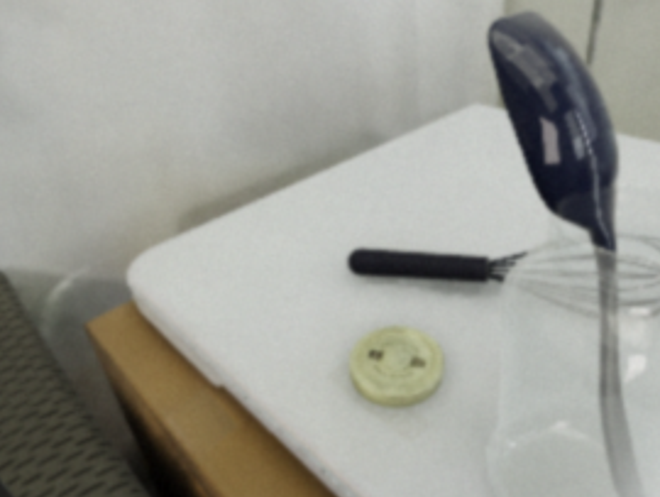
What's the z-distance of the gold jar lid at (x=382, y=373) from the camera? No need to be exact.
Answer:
Close to 0.34 m.
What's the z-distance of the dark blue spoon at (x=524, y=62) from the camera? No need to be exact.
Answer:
Close to 0.16 m.
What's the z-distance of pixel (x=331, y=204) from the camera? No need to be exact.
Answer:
Close to 0.57 m.
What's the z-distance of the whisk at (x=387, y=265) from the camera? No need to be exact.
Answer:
Close to 0.42 m.
